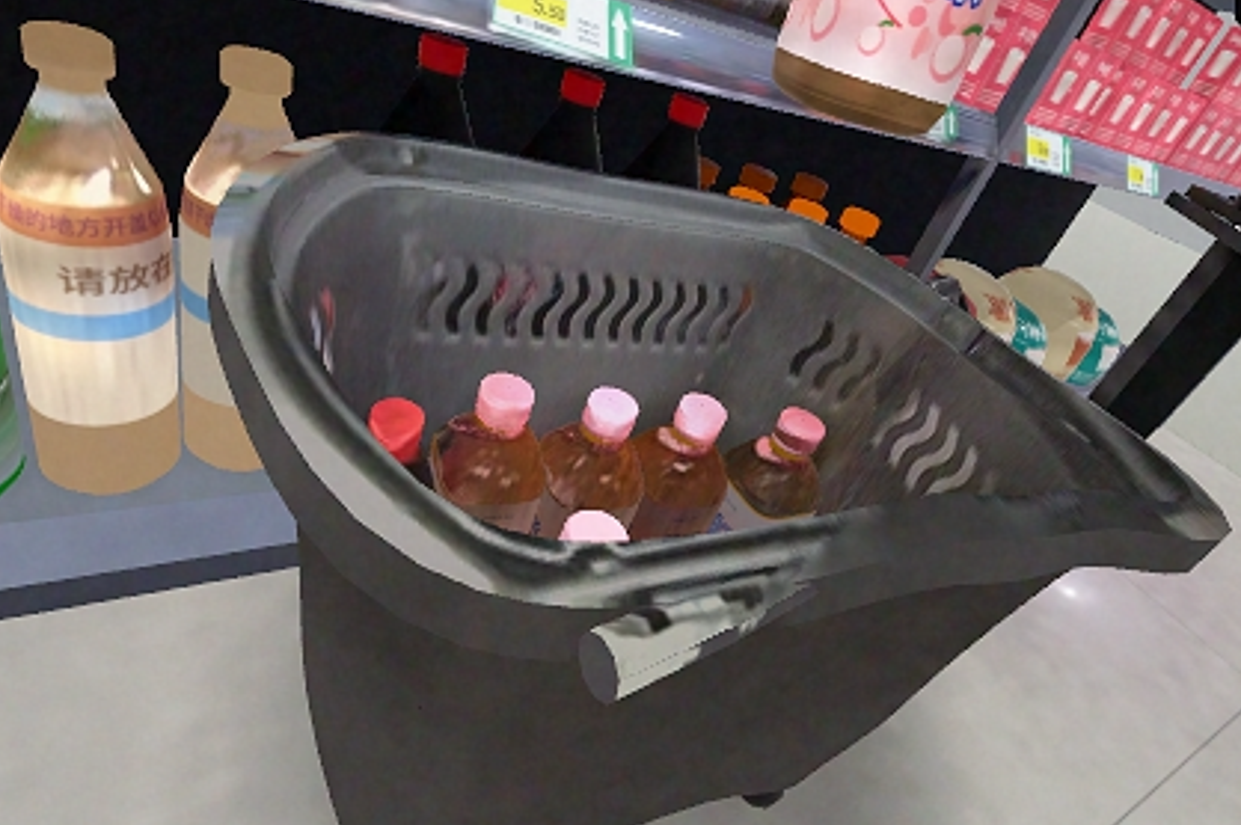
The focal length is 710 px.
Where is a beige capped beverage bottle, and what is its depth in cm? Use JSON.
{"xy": [75, 155], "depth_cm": 37.7}
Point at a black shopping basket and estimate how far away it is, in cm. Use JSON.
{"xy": [429, 687], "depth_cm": 27.0}
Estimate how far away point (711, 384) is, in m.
0.656
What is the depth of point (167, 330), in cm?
46.3
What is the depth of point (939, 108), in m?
0.337
